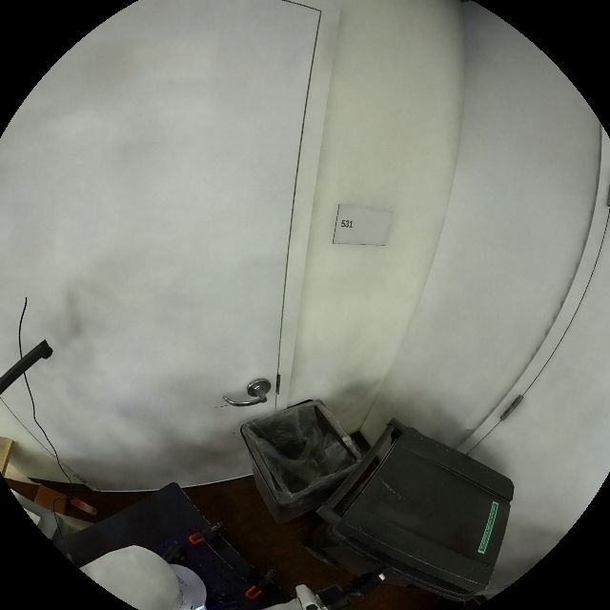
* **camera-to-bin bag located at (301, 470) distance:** 43 inches
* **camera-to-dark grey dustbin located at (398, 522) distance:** 16 inches
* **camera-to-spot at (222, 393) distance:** 30 inches
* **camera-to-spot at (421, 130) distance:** 22 inches
